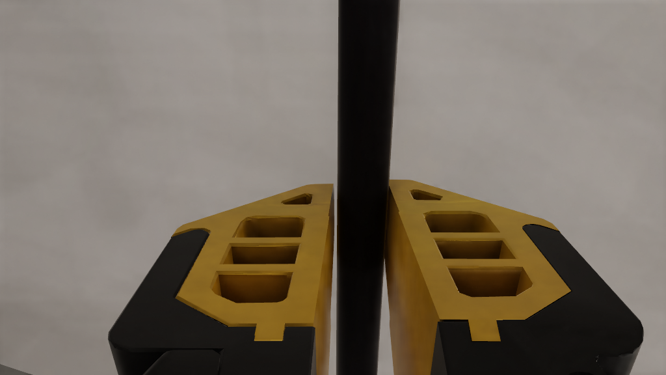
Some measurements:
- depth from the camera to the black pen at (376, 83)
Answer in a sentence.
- The black pen at (376, 83) sits 12.9cm from the camera.
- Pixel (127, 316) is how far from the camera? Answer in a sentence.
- Looking through the camera, pixel (127, 316) is about 9.8cm away.
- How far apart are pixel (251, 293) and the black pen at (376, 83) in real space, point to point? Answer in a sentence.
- The distance of pixel (251, 293) from the black pen at (376, 83) is about 4.1cm.
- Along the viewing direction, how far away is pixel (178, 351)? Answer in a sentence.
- By my estimate, pixel (178, 351) is 9.0cm from the camera.
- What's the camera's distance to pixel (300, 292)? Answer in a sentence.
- The distance between the lens and pixel (300, 292) is 10.5cm.
